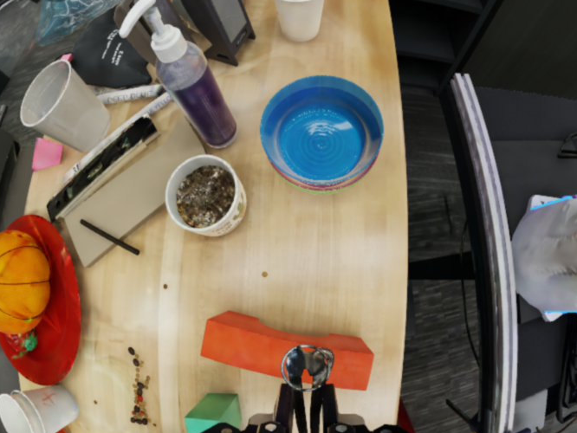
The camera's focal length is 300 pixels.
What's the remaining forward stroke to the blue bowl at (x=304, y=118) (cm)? 17.4 cm.
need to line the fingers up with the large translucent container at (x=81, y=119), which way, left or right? Left.
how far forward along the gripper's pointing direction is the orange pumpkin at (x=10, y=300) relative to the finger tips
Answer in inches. 2.5 in.
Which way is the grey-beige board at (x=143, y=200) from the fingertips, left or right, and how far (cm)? Left 20.7 cm.
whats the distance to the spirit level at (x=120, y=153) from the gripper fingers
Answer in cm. 36.4 cm.
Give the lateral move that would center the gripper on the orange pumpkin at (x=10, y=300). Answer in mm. Left 353 mm.
